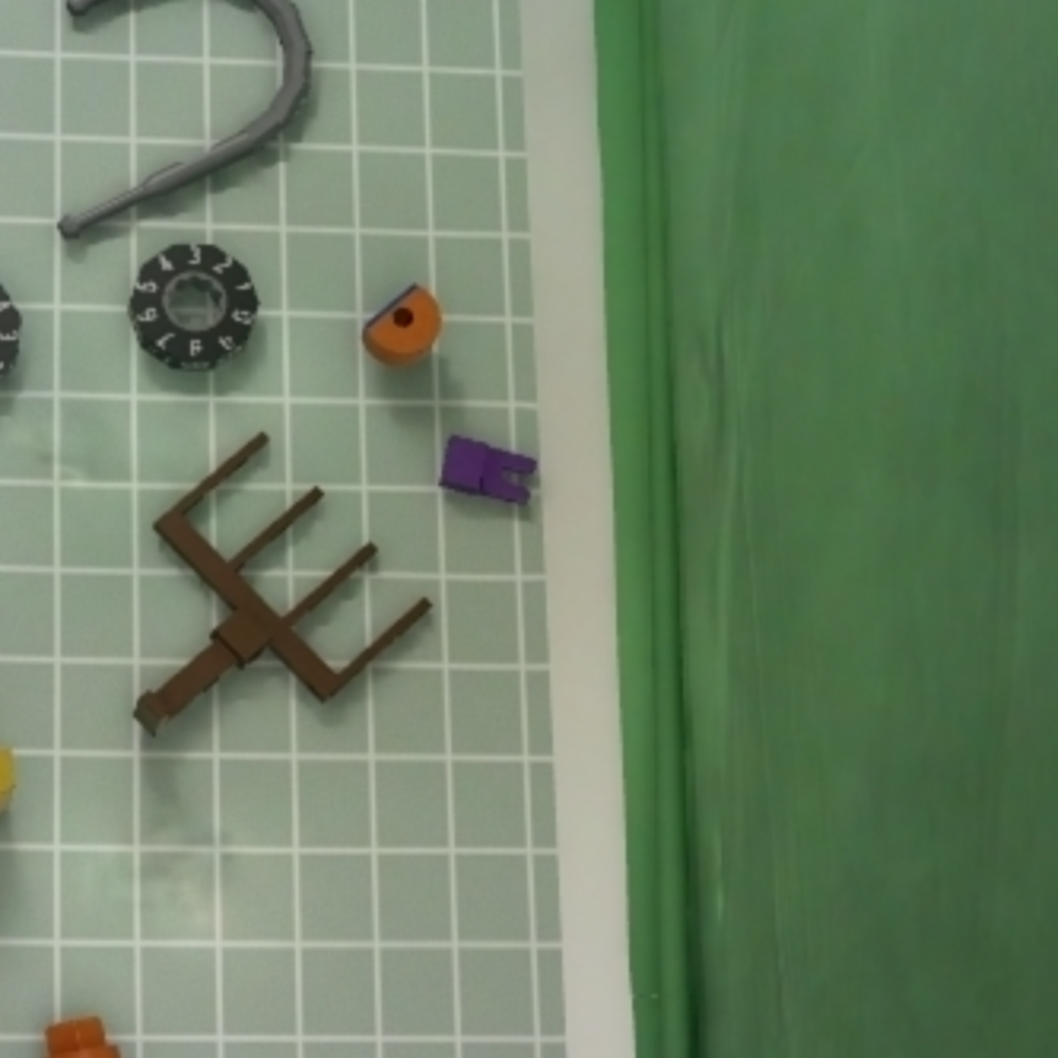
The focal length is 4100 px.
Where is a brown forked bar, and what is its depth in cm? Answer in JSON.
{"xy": [258, 633], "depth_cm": 206.0}
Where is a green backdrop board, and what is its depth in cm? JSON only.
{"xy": [1030, 827], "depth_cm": 150.4}
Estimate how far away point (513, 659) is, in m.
2.089
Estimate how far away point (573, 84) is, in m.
2.208
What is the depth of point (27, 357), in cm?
210.7
